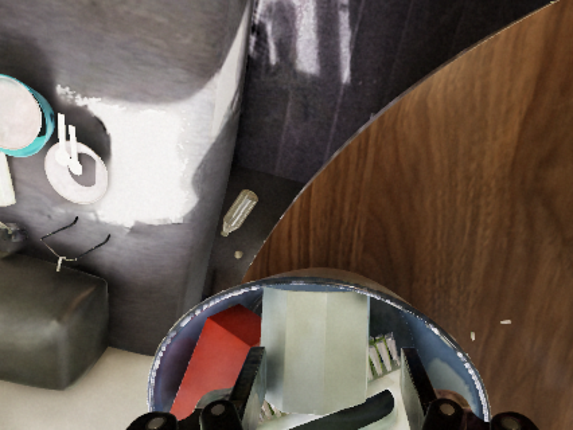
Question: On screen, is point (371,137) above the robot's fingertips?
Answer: yes

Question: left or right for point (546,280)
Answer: right

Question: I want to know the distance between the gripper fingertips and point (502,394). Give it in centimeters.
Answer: 15.1 cm

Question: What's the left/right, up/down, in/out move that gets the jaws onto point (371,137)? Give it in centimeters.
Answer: right: 2.1 cm, up: 10.3 cm, forward: 4.8 cm

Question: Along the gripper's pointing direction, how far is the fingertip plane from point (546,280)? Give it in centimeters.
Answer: 5.1 cm

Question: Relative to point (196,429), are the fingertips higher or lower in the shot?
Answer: higher

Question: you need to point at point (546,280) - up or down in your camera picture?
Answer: up

